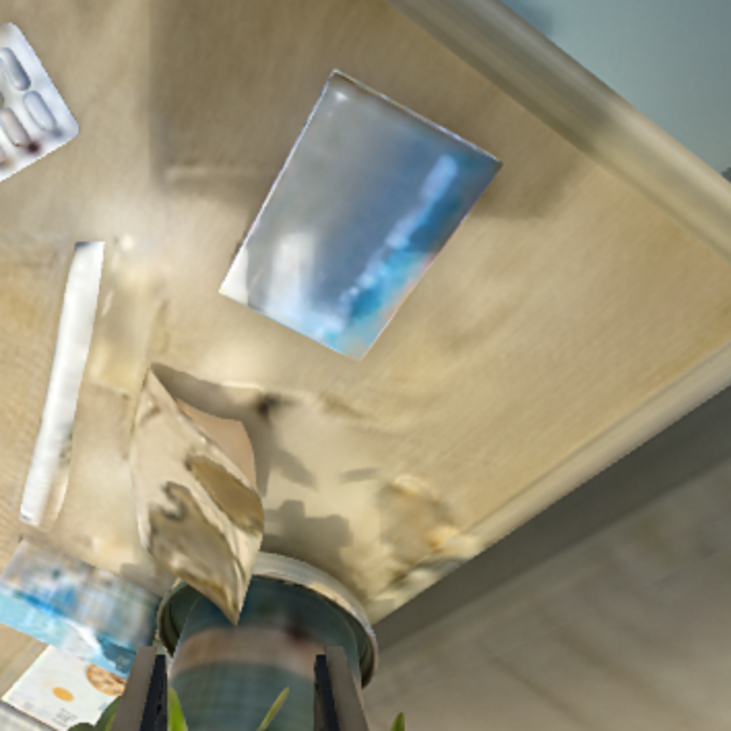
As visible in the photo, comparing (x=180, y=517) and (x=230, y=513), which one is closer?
(x=230, y=513)

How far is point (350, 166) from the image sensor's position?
0.203 m

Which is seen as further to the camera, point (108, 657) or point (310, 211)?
point (108, 657)

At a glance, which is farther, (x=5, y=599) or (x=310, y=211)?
(x=5, y=599)

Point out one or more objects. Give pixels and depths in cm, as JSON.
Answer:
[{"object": "round plant container", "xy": [335, 589], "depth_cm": 37.5}, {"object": "small light blue carton", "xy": [58, 591], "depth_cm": 35.8}]

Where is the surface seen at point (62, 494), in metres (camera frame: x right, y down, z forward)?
(-0.206, 0.088, 0.342)

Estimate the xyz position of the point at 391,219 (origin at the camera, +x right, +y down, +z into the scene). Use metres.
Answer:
(0.010, -0.061, 0.217)

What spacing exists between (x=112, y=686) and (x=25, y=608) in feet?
0.563

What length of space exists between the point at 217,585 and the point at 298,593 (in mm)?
59

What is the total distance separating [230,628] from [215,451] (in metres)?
0.142

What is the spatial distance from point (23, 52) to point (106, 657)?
38.7 centimetres

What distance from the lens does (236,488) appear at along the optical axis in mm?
281

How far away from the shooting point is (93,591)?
0.373m

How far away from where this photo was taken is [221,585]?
341 mm

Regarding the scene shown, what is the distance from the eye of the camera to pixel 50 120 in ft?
0.661

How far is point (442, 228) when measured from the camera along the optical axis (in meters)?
0.220

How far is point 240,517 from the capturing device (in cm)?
29.6

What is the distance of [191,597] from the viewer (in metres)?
0.396
